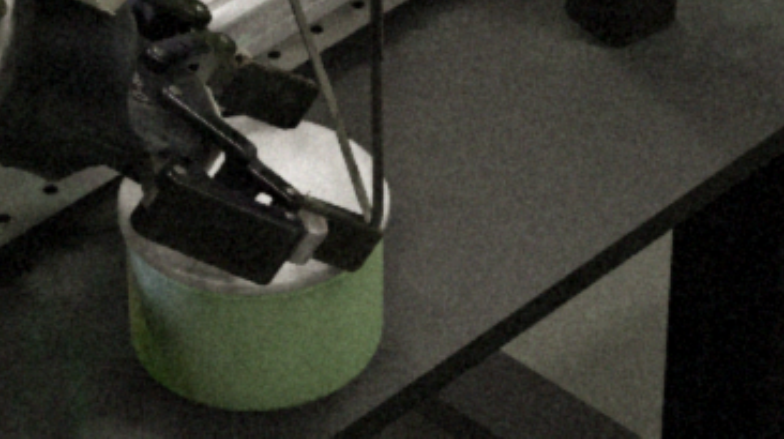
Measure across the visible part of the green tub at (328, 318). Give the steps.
Physical span ≈ 9.8 cm
Opposite edges: (131, 327), (383, 323)
Apparent span = √((383 − 131)² + (327 − 323)²) = 252 px
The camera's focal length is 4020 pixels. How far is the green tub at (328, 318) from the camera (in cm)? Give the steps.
Depth = focal length × physical span ÷ apparent span = 4020 × 9.8 ÷ 252 = 156.3 cm
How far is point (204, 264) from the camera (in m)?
1.51
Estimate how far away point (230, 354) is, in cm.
152.6
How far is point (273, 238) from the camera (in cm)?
145.0
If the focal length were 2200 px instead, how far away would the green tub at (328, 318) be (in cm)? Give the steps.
Depth = focal length × physical span ÷ apparent span = 2200 × 9.8 ÷ 252 = 85.6 cm
